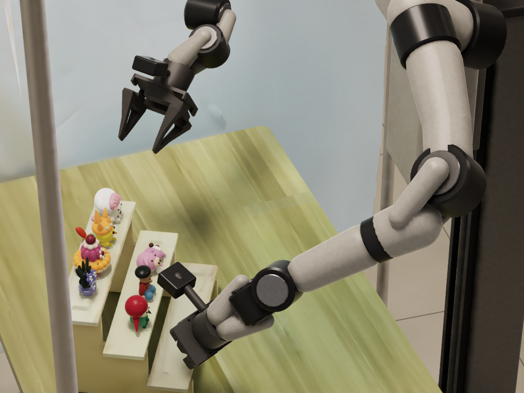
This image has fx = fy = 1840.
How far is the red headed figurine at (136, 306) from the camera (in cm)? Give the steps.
Physical size ≈ 5.5 cm
Opposite edges: (131, 295), (146, 327)
Size in the image = √((146 − 131)² + (327 − 295)²) = 35 px
Distance from the camera = focal length × physical size / size in the image = 1840 × 5.5 / 35 = 289.1 cm
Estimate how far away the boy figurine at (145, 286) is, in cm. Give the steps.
Physical size ≈ 5.6 cm
Opposite edges: (141, 265), (149, 300)
Size in the image = √((149 − 141)² + (300 − 265)²) = 36 px
Distance from the camera = focal length × physical size / size in the image = 1840 × 5.6 / 36 = 286.2 cm
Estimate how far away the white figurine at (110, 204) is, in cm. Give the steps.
Physical size ≈ 5.0 cm
Opposite edges: (96, 193), (121, 212)
Size in the image = √((121 − 96)² + (212 − 193)²) = 31 px
Distance from the camera = focal length × physical size / size in the image = 1840 × 5.0 / 31 = 296.8 cm
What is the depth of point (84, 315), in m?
2.699
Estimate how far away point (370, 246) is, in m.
2.493
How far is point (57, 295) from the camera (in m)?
2.035
